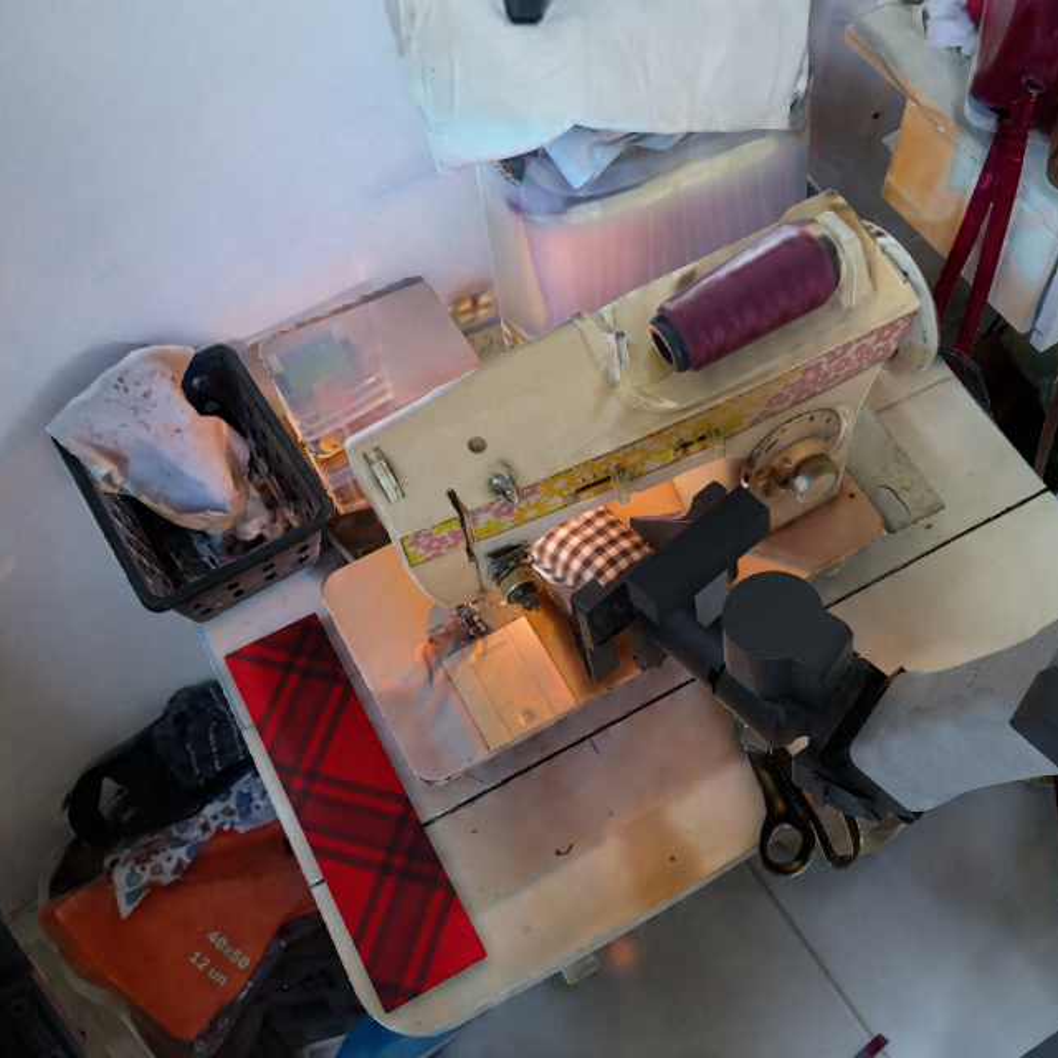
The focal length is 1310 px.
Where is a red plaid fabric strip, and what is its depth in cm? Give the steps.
Position in the image: (301, 723)
Endpoints: (304, 835), (403, 786)
Size in the image = √((403 - 304)² + (835 - 786)²) = 110 px
Actual size ≈ 7.2 cm
Depth = focal length · actual size / size in the image = 1310 · 7.2 / 110 = 85.7 cm
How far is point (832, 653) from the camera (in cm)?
71.2
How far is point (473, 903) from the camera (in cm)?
87.1
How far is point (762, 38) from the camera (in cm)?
86.5
